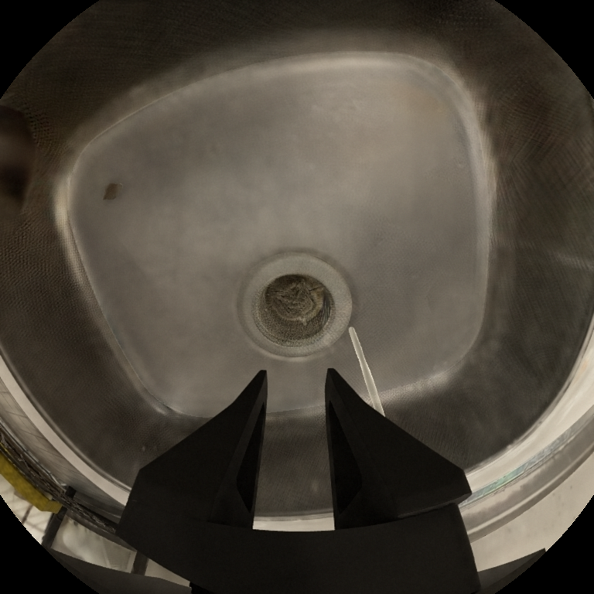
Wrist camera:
alignment move for the spot at x=401, y=407? -> Right 106 millimeters and down 112 millimeters
Say the depth of the brown debris at x=285, y=295. -> 201 millimeters
If the end effector wanted to touch the spot at x=43, y=261, how should it shift along each of its own axes? -> Left 219 millimeters, up 53 millimeters and forward 48 millimeters
Please give the three-axis offset from the jaws to the spot at x=558, y=235. -> Right 183 millimeters, up 78 millimeters and forward 25 millimeters
Which side of the fingers is the brown debris at x=285, y=295 on, and how far over? -> Left 9 millimeters
With 30 millimeters more along my pointing direction, would I still be short of the spot at x=401, y=407? (yes/no) -> Yes
